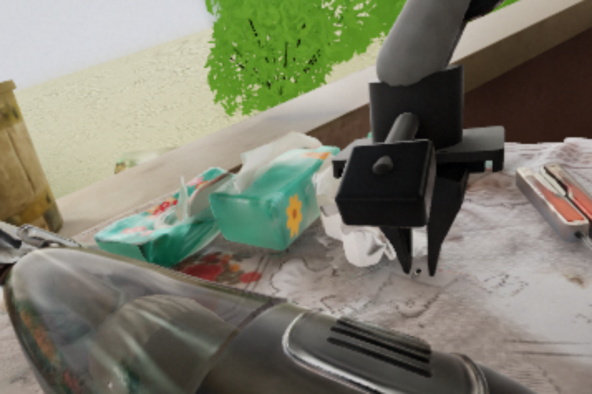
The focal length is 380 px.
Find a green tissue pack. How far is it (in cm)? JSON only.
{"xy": [252, 206], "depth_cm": 36.2}
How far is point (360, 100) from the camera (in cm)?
85.4
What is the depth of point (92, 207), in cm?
73.3
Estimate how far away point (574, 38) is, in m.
1.293
